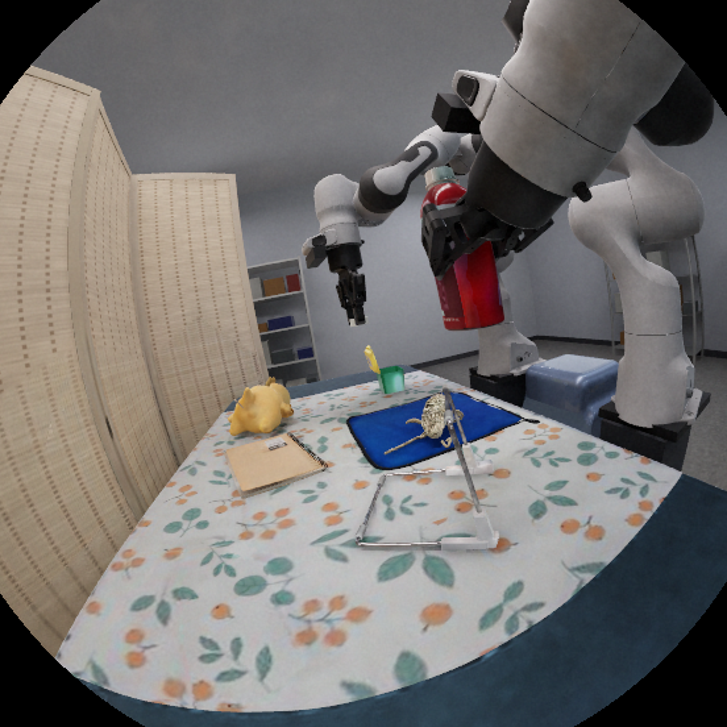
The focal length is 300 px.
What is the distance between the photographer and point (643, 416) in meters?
0.32

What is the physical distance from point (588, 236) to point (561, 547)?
17.23 inches

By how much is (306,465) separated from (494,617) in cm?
37.2

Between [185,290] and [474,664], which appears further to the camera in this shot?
[185,290]

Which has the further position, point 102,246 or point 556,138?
point 102,246

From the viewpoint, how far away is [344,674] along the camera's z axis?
0.429ft

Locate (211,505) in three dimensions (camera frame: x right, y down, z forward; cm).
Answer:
(-23.0, 21.8, 38.1)

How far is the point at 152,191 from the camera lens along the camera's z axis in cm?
83.7

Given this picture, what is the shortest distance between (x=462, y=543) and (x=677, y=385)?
1.310 ft

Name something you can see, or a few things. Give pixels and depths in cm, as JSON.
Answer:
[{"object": "red juice bottle", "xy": [465, 278], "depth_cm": 27.6}, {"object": "metal rack", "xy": [480, 541], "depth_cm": 23.6}, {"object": "brown spiral notebook", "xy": [281, 468], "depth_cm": 47.4}, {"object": "yellow plush toy", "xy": [274, 398], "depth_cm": 70.0}]

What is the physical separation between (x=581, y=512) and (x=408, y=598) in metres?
0.20

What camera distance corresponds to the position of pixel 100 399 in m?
0.45

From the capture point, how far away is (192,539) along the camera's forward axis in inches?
11.71

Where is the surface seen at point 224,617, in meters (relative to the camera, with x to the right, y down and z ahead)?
(-0.124, 0.234, 0.183)

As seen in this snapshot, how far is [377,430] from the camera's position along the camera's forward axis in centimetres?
59.6

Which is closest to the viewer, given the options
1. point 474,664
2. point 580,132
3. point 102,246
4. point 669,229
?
point 580,132

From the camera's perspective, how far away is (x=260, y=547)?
0.29m

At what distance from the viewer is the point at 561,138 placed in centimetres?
10.0
